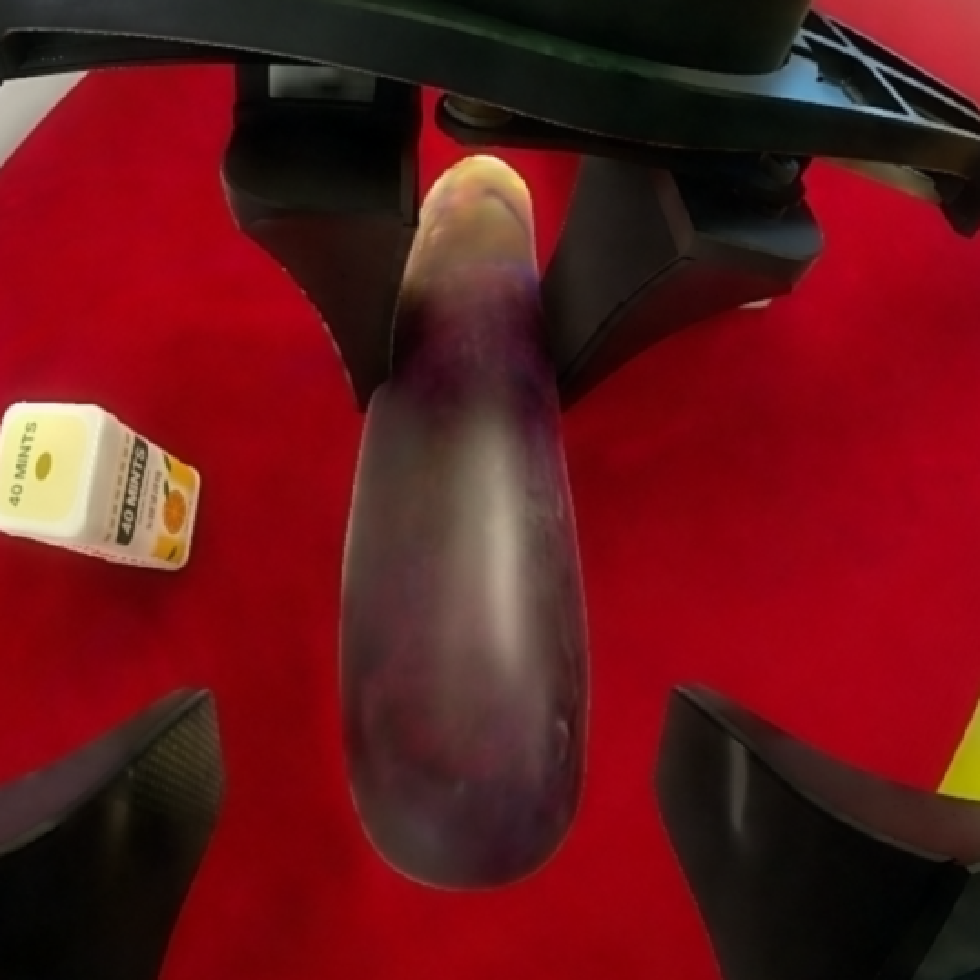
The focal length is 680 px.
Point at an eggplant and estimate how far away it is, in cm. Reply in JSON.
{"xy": [489, 702], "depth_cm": 9.8}
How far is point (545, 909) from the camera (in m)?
0.223
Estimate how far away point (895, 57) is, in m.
0.080
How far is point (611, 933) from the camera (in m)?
0.219
